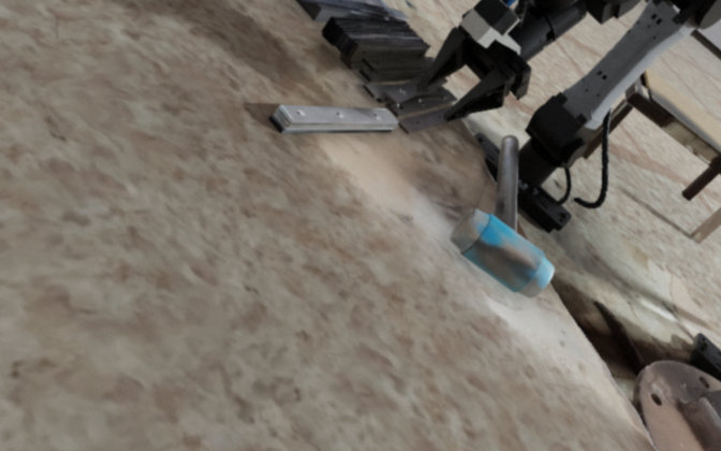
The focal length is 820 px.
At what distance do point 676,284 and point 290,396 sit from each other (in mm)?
1064

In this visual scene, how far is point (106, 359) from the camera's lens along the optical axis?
491mm

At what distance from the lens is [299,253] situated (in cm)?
67.8

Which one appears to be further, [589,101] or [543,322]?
[589,101]

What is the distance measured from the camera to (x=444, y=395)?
0.656 metres

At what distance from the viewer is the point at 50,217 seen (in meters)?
0.546

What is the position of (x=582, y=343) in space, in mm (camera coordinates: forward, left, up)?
(861, -231, -122)

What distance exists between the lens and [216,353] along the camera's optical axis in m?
0.545

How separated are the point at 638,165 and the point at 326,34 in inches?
41.46

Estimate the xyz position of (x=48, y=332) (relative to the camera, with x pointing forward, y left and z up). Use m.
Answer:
(0.481, 0.181, -0.062)

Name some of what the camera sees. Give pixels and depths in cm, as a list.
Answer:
- dark metal bar (412,52): 112.4 cm
- silver perforated strip (291,111): 80.4 cm
- small low table (686,125): 157.8 cm
- hammer (476,243): 80.6 cm

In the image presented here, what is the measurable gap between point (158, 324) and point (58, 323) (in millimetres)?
66

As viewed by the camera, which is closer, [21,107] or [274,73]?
[21,107]

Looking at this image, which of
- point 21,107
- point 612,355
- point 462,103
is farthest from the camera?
point 612,355

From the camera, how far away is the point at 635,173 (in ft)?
5.814

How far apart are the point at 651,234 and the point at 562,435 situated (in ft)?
3.049

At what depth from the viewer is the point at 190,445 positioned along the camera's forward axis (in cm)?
48.2

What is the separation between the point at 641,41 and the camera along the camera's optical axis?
1.133 meters
